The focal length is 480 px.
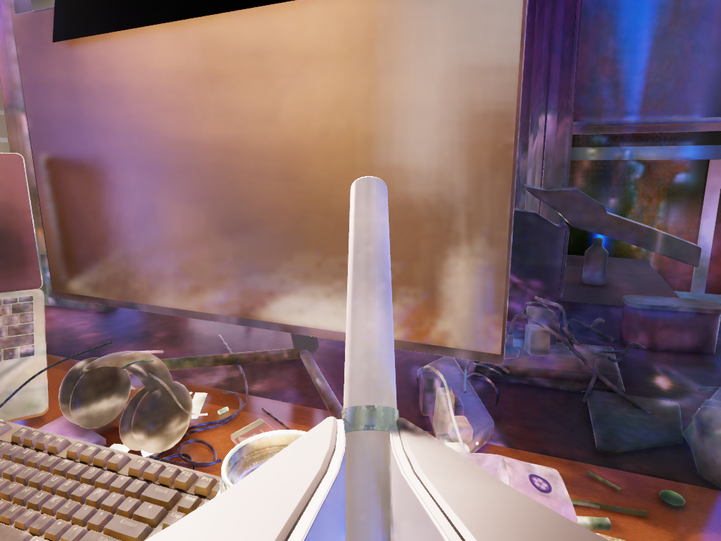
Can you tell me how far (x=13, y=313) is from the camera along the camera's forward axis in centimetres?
70.7

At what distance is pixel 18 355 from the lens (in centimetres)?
67.1

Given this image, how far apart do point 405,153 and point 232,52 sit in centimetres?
24.3

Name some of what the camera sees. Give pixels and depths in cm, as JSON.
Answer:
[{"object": "small bottle", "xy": [593, 259], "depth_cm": 132.7}, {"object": "thin strip", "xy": [619, 508], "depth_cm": 46.8}, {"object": "headphones", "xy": [103, 379], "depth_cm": 61.5}, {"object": "dark pouch", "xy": [630, 424], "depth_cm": 61.1}, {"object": "purple tub", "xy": [702, 325], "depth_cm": 83.2}]

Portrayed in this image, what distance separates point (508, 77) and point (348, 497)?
452 mm

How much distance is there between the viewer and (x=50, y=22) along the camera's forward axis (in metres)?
0.654

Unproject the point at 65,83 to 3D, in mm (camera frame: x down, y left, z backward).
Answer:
(-262, 414, -667)

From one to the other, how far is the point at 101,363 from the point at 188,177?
0.833 ft

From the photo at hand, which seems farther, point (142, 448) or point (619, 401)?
point (619, 401)

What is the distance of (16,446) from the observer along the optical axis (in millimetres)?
515

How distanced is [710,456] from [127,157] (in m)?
0.788

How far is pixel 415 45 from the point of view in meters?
0.474

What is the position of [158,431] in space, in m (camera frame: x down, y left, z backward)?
(0.184, 0.230, -0.544)

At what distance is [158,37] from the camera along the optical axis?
591 millimetres

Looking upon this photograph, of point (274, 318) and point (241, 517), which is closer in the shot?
point (241, 517)

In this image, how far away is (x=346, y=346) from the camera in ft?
0.292

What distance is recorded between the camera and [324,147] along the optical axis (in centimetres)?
53.4

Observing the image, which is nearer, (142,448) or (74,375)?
(142,448)
